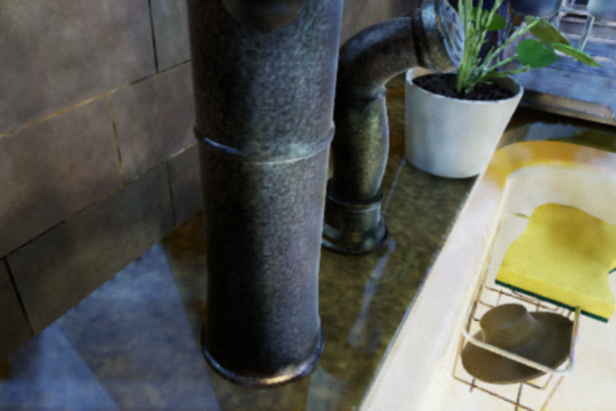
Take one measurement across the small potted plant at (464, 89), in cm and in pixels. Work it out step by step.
Real span ≈ 13.0 cm
Opposite edges: (405, 141), (546, 20)
Apparent span = √((546 − 405)² + (141 − 20)²) = 186 px
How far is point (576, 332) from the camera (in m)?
0.329
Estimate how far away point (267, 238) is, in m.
0.167
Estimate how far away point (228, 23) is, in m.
0.130
